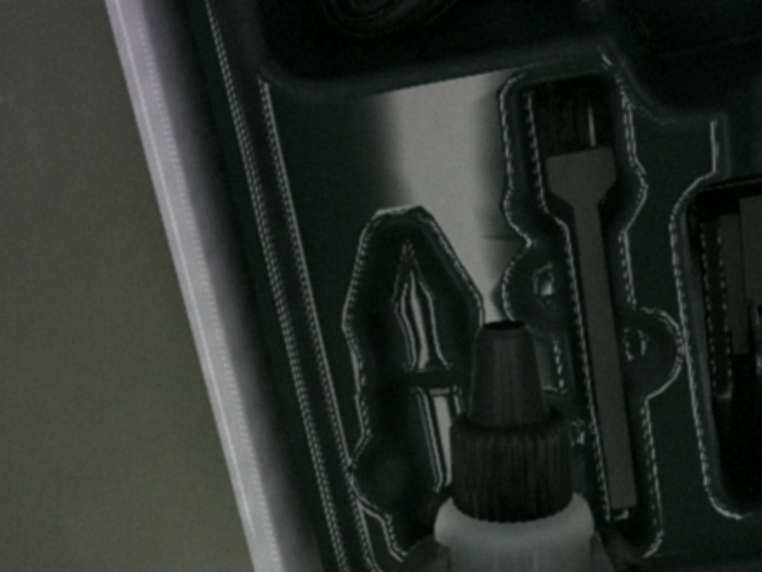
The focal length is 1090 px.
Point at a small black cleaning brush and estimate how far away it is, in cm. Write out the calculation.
Position in the image: (587, 174)
Opposite edges: (566, 80), (628, 507)
Size in the image = sqrt((628 - 566)^2 + (507 - 80)^2) = 431 px
Actual size: about 7.8 cm
Distance from the camera = focal length * actual size / size in the image = 1090 * 7.8 / 431 = 19.7 cm
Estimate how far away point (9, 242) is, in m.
0.24
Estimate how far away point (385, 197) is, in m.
0.18
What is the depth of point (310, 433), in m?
0.19
